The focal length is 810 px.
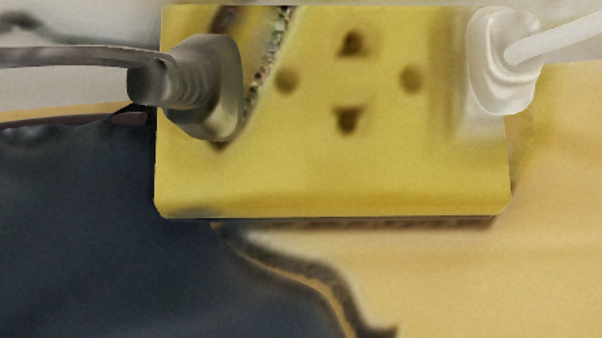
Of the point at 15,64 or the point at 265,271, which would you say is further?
the point at 265,271

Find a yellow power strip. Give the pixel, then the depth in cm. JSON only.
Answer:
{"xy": [307, 117], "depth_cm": 22.3}

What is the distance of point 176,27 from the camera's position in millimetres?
231

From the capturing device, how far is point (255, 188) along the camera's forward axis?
0.216m

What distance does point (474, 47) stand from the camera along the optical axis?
0.215 meters

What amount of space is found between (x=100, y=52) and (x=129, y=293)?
0.295 ft

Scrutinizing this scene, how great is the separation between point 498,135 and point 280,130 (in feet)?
0.198

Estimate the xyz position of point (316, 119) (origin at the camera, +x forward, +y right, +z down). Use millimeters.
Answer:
(223, 4, -14)

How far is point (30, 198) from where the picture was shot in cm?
21.7

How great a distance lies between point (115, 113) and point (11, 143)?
0.101 ft

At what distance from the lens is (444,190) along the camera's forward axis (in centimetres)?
21.6

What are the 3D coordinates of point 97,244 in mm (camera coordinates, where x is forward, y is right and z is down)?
(227, -56, 21)

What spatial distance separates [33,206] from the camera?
0.218 metres

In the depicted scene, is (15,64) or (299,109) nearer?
(15,64)

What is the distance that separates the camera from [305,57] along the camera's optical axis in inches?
9.01

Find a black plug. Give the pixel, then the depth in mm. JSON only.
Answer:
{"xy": [206, 98], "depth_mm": 183}

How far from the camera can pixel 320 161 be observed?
0.718ft
